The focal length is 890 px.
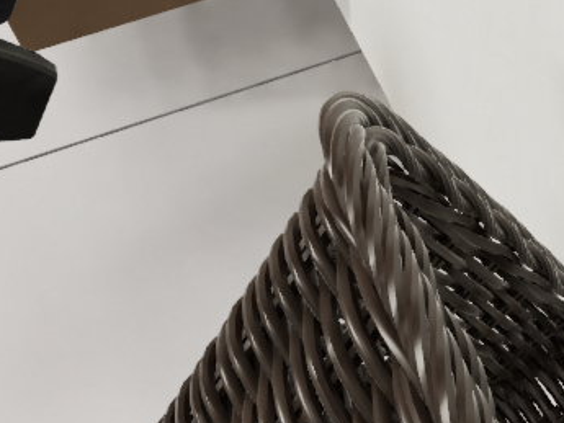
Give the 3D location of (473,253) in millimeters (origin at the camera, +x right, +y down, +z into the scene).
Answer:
(53, 12, 245)

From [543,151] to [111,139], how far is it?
419mm

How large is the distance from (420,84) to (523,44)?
0.550 ft

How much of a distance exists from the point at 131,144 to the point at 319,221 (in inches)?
20.46

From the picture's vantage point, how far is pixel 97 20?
634 mm

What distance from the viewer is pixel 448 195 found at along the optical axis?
0.717 feet

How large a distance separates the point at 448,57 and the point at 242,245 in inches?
9.61

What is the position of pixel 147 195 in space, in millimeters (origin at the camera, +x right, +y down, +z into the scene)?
(-95, -12, 650)

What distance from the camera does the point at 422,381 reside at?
0.135 m

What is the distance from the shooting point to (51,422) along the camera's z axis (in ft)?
1.848

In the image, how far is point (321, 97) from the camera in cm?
67.8

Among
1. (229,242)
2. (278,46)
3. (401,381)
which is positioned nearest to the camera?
(401,381)

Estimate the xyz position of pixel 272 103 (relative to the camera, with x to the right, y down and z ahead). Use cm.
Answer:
(-0.7, -8.2, 68.2)

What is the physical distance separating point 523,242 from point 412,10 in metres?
0.227

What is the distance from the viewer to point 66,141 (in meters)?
0.691

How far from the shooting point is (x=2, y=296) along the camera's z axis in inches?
24.43

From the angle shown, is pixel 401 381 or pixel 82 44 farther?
pixel 82 44

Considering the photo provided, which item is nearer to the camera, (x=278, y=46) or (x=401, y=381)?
(x=401, y=381)

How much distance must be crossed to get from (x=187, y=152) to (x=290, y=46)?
0.412 feet

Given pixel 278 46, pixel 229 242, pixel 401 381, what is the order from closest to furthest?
1. pixel 401 381
2. pixel 229 242
3. pixel 278 46

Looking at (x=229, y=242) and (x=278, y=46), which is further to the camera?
(x=278, y=46)

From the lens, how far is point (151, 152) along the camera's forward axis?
0.672 meters

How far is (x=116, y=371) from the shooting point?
575 millimetres
